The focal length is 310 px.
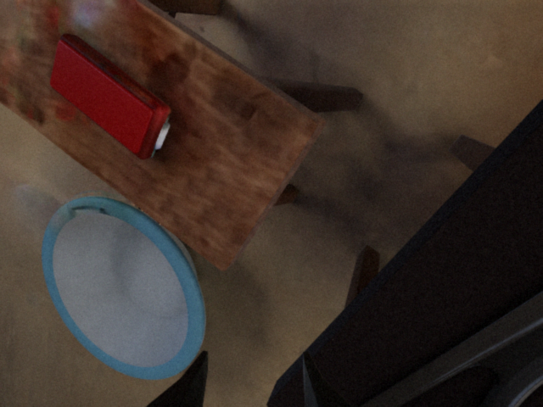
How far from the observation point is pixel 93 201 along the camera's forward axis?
593 mm

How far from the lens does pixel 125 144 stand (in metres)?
0.271

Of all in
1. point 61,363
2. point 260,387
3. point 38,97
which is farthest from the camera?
point 61,363

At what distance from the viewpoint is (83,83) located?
26.9 cm

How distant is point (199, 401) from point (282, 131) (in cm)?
18.1

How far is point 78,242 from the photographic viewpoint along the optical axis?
71.0cm

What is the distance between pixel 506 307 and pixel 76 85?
36.3 centimetres

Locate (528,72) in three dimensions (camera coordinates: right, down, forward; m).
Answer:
(0.344, -0.176, 0.412)

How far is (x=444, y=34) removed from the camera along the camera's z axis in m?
0.432

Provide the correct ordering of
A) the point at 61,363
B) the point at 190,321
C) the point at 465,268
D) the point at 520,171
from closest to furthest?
1. the point at 520,171
2. the point at 465,268
3. the point at 190,321
4. the point at 61,363

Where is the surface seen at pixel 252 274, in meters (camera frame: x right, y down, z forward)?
(-0.041, 0.152, 0.659)

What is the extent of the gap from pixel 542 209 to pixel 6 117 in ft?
3.492

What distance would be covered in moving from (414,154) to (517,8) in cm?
21.7

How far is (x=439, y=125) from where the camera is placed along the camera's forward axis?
0.465 metres

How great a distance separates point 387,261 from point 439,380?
0.362 m

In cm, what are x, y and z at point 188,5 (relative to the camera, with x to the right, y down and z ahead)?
(-12.2, -29.1, 45.2)

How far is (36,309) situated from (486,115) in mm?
1293

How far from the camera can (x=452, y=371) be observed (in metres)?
0.195

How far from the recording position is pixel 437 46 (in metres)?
0.439

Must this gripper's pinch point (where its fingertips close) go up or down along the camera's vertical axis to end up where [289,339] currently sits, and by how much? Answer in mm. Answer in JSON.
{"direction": "down", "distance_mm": 201}

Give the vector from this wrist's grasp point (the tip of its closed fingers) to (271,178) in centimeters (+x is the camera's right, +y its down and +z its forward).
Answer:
(0.8, -11.7, 8.0)

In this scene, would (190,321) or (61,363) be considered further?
(61,363)

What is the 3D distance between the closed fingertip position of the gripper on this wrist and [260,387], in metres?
0.667

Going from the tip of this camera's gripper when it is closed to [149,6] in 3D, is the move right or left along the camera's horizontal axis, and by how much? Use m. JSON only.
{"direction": "left", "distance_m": 0.095}

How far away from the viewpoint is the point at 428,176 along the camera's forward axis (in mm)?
489

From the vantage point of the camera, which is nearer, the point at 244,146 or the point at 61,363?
the point at 244,146

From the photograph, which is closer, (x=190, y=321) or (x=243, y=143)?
(x=243, y=143)
